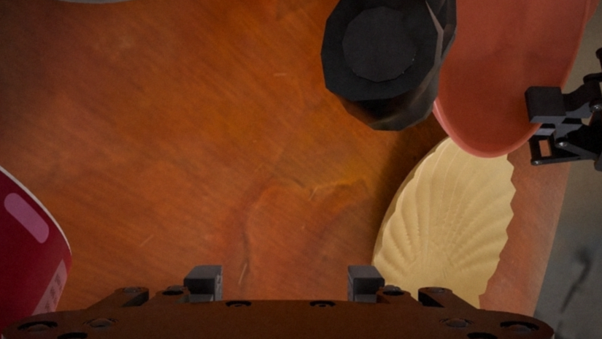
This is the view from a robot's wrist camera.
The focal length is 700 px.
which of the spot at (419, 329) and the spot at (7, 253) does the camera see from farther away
The spot at (7, 253)

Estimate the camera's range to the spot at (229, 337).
0.110 metres

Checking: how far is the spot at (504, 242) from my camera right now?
0.504 metres

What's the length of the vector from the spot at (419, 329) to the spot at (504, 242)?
0.411 metres

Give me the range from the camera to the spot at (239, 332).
0.112 metres

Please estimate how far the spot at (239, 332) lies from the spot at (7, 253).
0.083 metres

